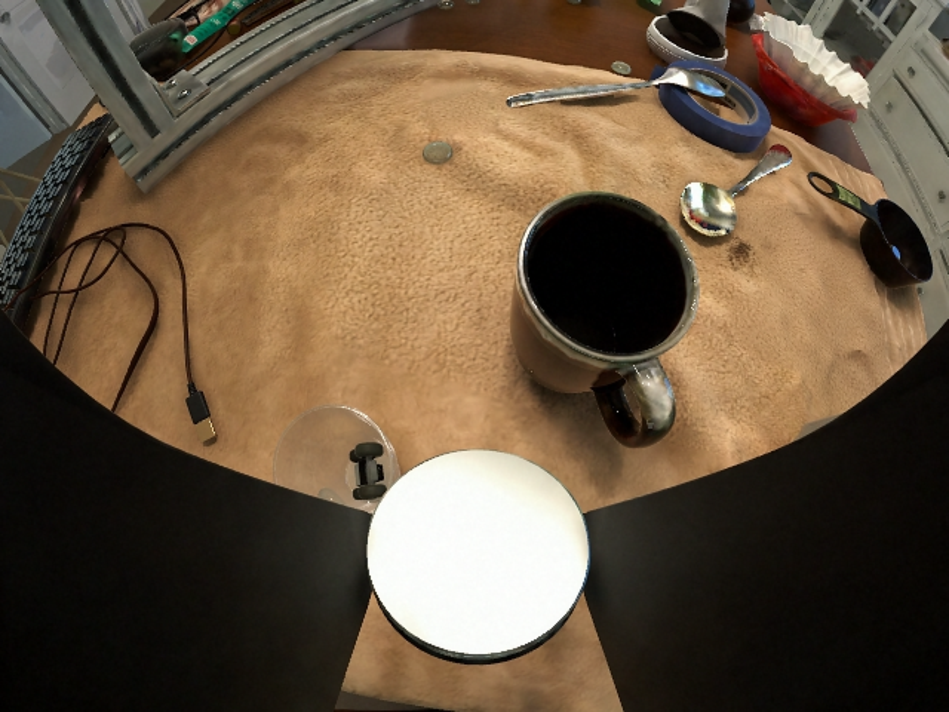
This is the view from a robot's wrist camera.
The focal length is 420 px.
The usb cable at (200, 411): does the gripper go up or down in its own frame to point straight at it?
Down.
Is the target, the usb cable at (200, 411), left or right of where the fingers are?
Left.
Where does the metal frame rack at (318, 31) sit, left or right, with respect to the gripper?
Left.
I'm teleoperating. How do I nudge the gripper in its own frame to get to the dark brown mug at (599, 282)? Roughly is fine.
Right: 7 cm, then up: 3 cm, then forward: 15 cm.
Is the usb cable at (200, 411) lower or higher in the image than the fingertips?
Higher.
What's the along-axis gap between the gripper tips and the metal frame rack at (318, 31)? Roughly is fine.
30 cm.
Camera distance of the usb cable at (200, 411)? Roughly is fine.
22 cm.
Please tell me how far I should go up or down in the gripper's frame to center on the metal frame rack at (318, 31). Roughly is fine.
Up: 26 cm.
